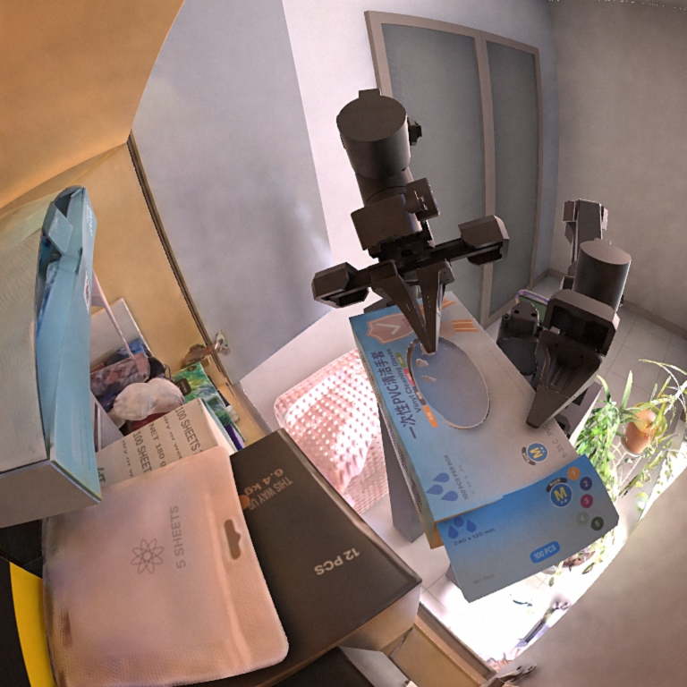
From where the picture was taken, the blue glove box at <486, 496> is about 19.6 centimetres away.
The flat beige packet at <171, 527> appears at a camera distance of 19.6 centimetres.
The camera is separated from the potted plant at <644, 439> by 91.4 centimetres.
Relative to the camera, the leafy plant at <589, 451> sits at a depth of 73.0 centimetres.
